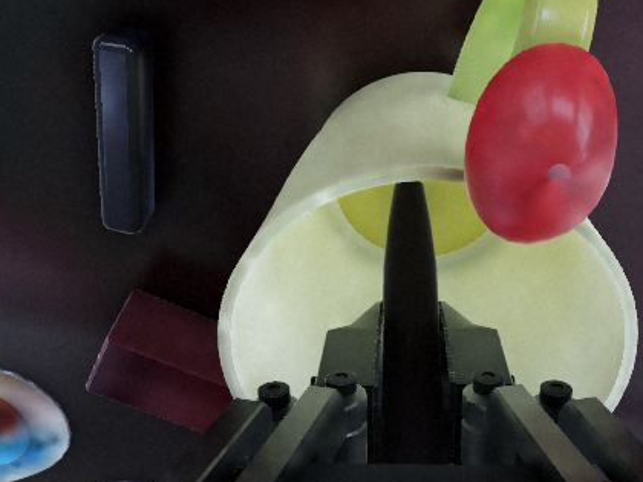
the black eraser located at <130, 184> lateral displacement from the gripper axis:
left by 9 cm
gap fingertips the blue orange rounded disc located at <0, 404>:
19 cm
EE-frame vertical error the black eraser:
up by 3 cm
forward gap from the fingertips along the gripper's axis to the black eraser:
3 cm
